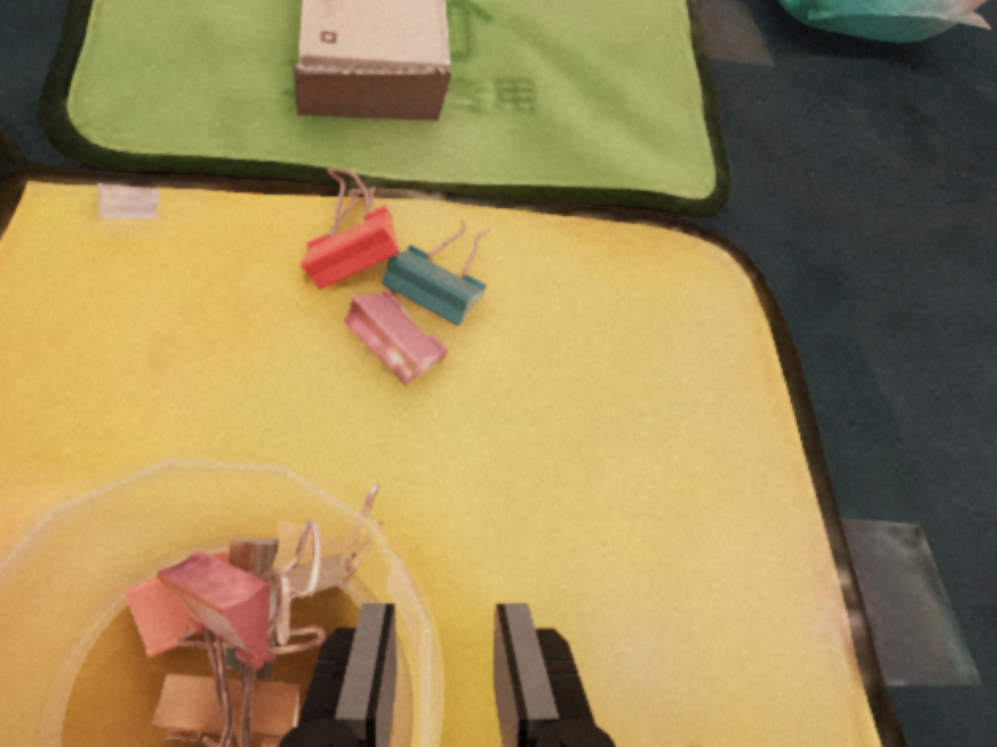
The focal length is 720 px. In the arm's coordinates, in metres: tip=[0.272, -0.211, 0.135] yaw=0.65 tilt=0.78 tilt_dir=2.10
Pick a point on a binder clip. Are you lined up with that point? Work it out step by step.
Binder clip: pixel (185, 706)
Where the gripper would land, going straight down: (418, 689)
Offset right in the image ≈ -0.057 m
Offset up in the image ≈ -0.007 m
Image right, in the arm's axes = (cos(yaw), sin(yaw)) = (cos(0.65), sin(0.65)) = (0.796, 0.605)
Image up, in the arm's axes = (-sin(yaw), cos(yaw)) = (-0.605, 0.796)
Move = offset right × image right + offset up × image up = -0.057 × (0.796, 0.605) + (-0.007) × (-0.605, 0.796) = (-0.041, -0.040) m
New position = tip + move = (0.272, -0.211) + (-0.041, -0.040) = (0.231, -0.251) m
Distance to move = √((-0.041)² + (-0.040)²) = 0.057 m
Lined up (within 0.02 m)? 0.057 ≥ 0.02, so no
